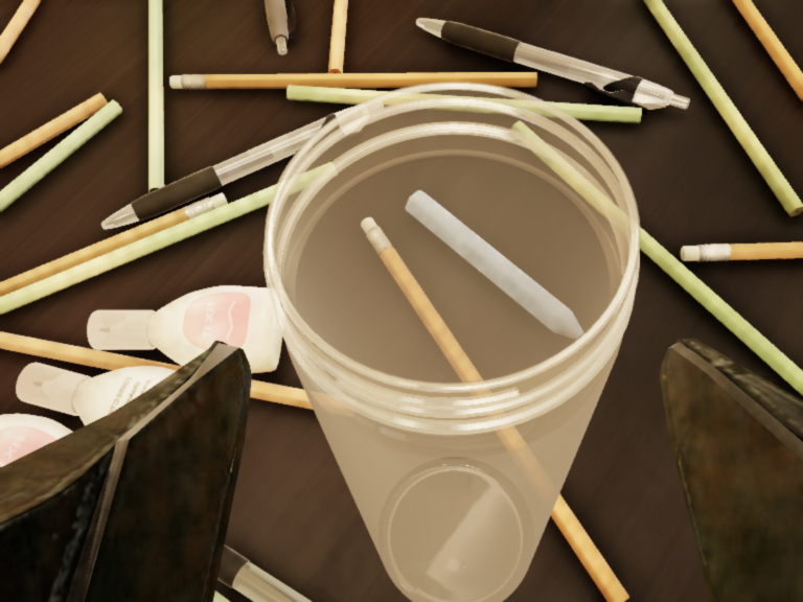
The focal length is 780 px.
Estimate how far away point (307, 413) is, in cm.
31.1
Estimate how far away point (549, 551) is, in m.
0.280
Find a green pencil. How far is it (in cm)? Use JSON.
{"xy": [697, 290], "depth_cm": 31.9}
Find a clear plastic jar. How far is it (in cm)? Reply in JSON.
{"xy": [459, 337], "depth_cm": 20.5}
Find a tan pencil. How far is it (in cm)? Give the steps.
Pixel: (402, 77)
Edge pixels: (169, 82), (537, 79)
Apparent span = sqrt((537 - 169)**2 + (82 - 79)**2) = 368 px
True span ~ 18.6 cm
Depth = focal length * true span / apparent span = 780 * 18.6 / 368 = 39.4 cm
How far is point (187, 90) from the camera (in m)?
0.403
